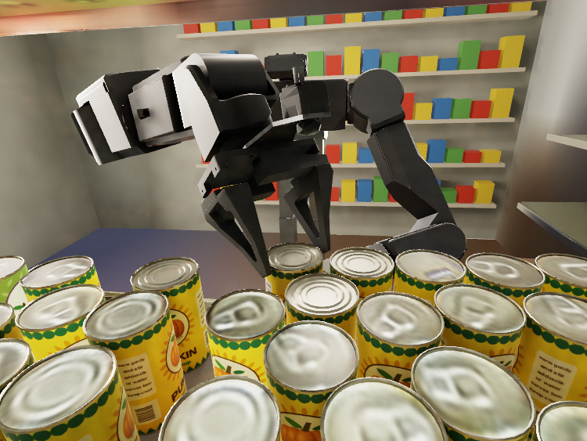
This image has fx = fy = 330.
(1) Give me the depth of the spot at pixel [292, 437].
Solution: The spot at pixel [292, 437] sits 0.18 m from the camera.
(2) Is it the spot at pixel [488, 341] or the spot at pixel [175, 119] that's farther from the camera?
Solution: Between the spot at pixel [488, 341] and the spot at pixel [175, 119], the one lying at greater depth is the spot at pixel [175, 119].
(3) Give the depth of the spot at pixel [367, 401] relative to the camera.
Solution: The range from the camera to the spot at pixel [367, 401] is 0.16 m.
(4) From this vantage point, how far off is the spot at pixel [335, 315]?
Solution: Seen from the camera, the spot at pixel [335, 315] lies at a depth of 0.22 m.
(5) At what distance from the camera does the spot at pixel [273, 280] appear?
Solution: Looking through the camera, the spot at pixel [273, 280] is about 0.28 m away.
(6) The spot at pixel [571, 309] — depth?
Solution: The spot at pixel [571, 309] sits 0.22 m from the camera.
